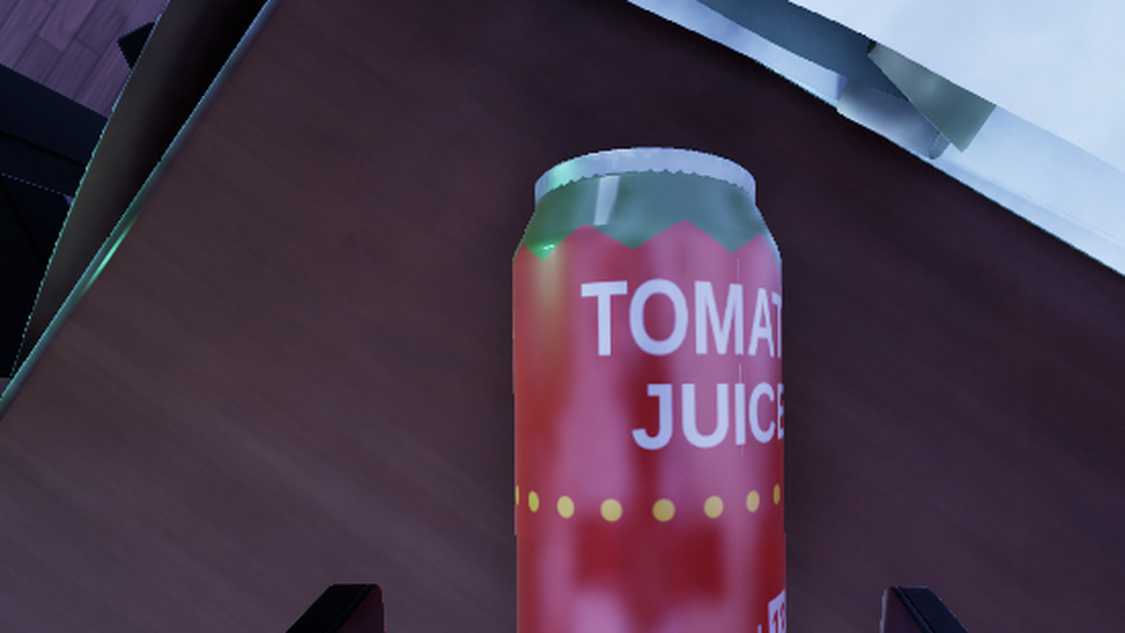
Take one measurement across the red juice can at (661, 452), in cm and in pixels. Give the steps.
Actual size ≈ 5.9 cm
Edge pixels: (514, 455), (783, 451)
Apparent size = √((783 - 514)² + (455 - 451)²) = 269 px
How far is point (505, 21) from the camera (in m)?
0.18
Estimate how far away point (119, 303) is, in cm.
18.1
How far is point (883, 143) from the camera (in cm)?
17.5
